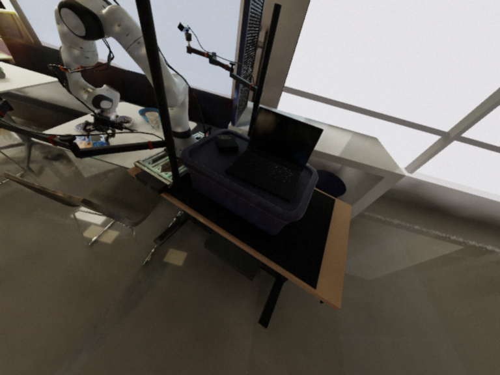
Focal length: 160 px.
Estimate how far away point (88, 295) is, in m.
1.111
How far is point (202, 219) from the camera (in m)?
0.760
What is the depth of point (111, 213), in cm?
87.0
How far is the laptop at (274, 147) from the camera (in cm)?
72.3
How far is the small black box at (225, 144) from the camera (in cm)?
78.5
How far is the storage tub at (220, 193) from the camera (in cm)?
78.3
